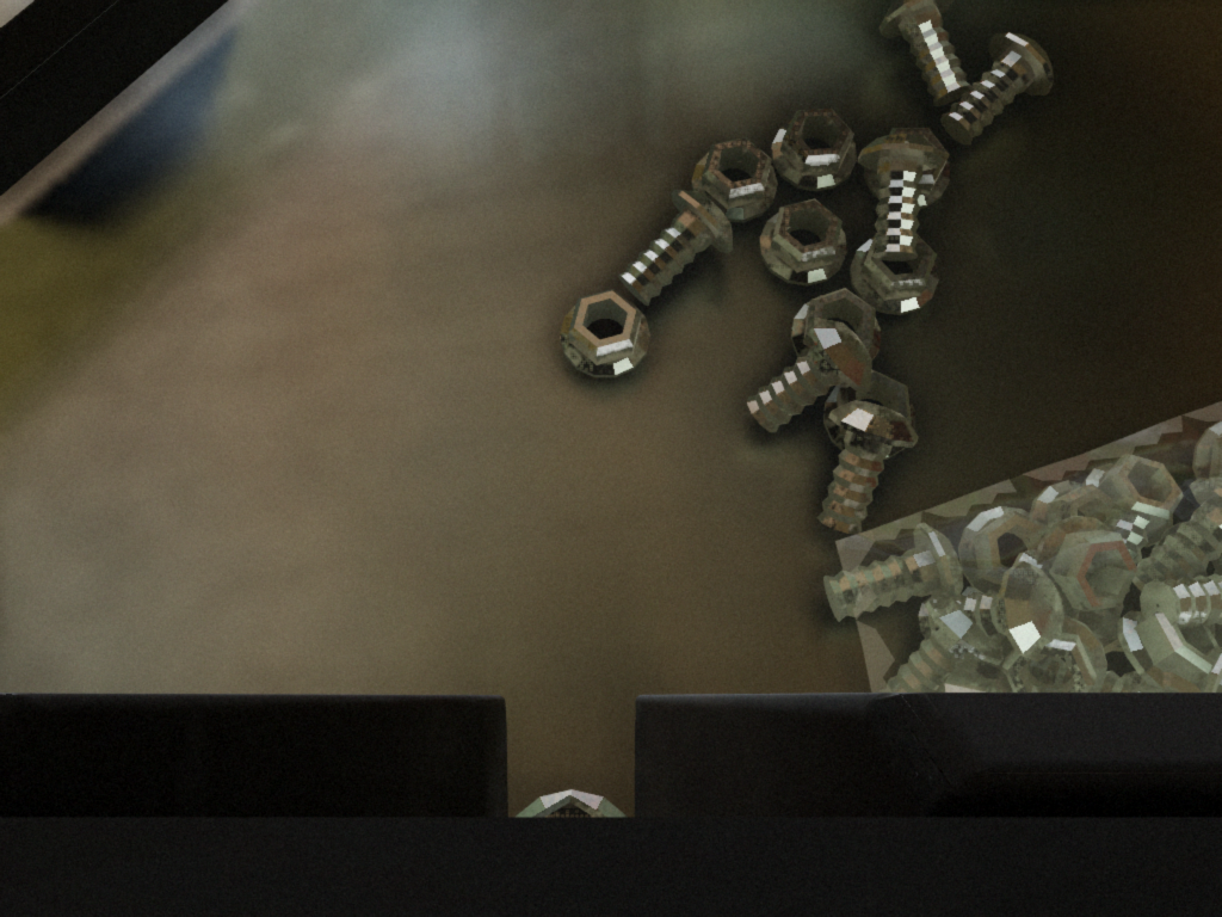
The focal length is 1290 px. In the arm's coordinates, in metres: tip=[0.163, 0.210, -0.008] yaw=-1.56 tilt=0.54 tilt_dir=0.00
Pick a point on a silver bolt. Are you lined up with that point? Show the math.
Silver bolt: at (850, 475)
Where the gripper would land: (581, 830)
Gap right in the picture ~ 0.030 m
Gap up in the picture ~ 0.039 m
Picture right, in the arm's axes = (cos(yaw), sin(yaw)) = (cos(-1.56), sin(-1.56)) = (0.011, -1.000)
Picture up, in the arm's axes = (-sin(yaw), cos(yaw)) = (1.000, 0.011)
Move = gap right * picture right + gap up * picture up = 0.030 * (0.011, -1.000) + 0.039 * (1.000, 0.011) = (0.039, -0.030) m
New position = tip + move = (0.163, 0.210) + (0.039, -0.030) = (0.202, 0.180) m
Length of the move = sqrt(0.039**2 + (-0.030)**2) = 0.049 m
Lined up (within 0.02 m)? 0.049 >= 0.02, so no
